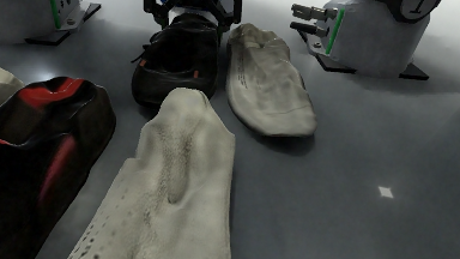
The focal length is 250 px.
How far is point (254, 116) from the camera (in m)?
0.278
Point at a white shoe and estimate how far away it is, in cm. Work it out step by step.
Pixel: (267, 95)
Opposite edges: (226, 99), (298, 71)
Size in pixels = sqrt((298 - 226)^2 + (99 - 71)^2) = 77 px
Physical size: about 9.6 cm
Depth = focal length * physical size / size in pixels = 250 * 9.6 / 77 = 31.2 cm
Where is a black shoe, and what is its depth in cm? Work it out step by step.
Pixel: (183, 67)
Opposite edges: (130, 61), (218, 61)
Size in pixels = 218 - 130 = 88 px
Physical size: about 13.2 cm
Depth = focal length * physical size / size in pixels = 250 * 13.2 / 88 = 37.5 cm
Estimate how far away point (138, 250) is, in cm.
14.4
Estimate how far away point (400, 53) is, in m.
0.388
